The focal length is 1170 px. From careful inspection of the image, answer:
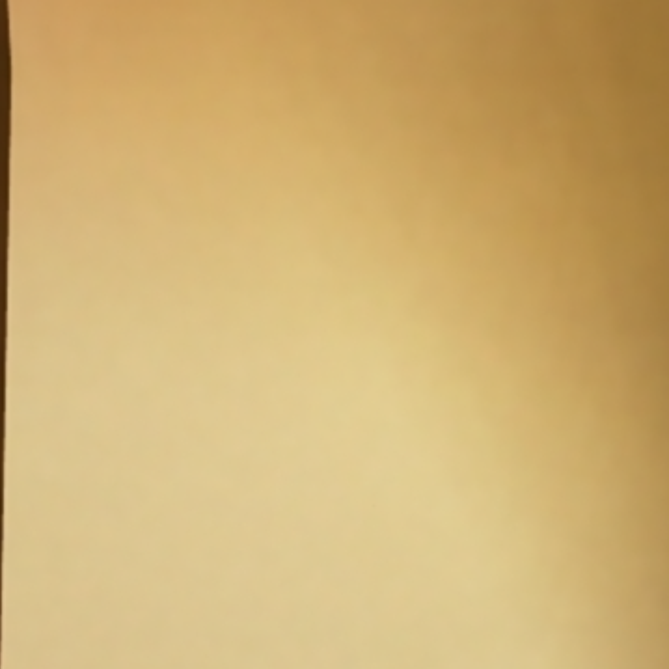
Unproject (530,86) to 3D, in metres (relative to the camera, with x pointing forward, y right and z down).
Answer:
(0.069, 0.012, -0.015)

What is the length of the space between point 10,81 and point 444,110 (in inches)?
1.05

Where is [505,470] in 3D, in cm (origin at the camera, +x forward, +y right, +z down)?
(7.3, 1.1, 0.9)

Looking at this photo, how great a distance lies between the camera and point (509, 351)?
0.236 ft

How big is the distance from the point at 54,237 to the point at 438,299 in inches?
0.94

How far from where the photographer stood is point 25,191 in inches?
2.90

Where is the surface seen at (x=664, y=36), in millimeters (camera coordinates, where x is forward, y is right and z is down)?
(68, 20, -18)

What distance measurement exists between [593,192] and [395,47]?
15mm

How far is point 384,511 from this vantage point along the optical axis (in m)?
0.074

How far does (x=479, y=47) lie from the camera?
0.069 metres

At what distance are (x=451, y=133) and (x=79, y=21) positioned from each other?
0.023 m

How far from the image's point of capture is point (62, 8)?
0.072 meters

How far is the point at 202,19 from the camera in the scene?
0.071 m

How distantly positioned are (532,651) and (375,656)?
1.0cm

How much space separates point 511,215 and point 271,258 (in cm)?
1.5

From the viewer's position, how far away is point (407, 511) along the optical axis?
0.074 m

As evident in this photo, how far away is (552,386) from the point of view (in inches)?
2.83

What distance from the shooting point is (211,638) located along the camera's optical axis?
0.077 metres
